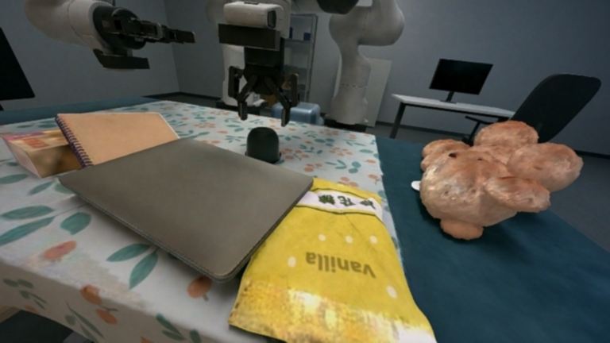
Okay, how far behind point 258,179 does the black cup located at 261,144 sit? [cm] About 11.4 cm.
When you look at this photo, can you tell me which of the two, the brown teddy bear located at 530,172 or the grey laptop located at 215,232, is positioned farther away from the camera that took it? The brown teddy bear.
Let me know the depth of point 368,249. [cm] About 22.9 cm.
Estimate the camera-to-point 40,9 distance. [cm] About 40.0 cm.
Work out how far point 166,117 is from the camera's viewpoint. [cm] About 68.3 cm.
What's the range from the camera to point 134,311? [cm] About 17.8 cm.
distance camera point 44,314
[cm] About 24.7 cm.
